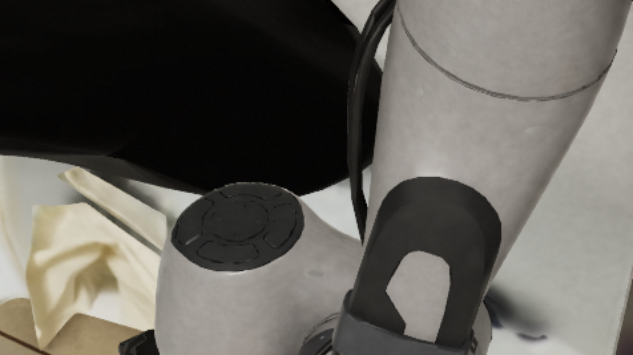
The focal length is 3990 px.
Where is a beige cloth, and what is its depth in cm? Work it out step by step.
Position in the image: (100, 271)
Edge pixels: (25, 280), (157, 254)
Apparent size = sqrt((157 - 25)^2 + (280 - 254)^2) = 135 px
True size ≈ 8.8 cm
Distance from the camera = focal length * true size / apparent size = 3990 * 8.8 / 135 = 260.1 cm
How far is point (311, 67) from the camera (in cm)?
264.0
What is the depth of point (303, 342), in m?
2.143
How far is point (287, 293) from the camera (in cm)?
209.0
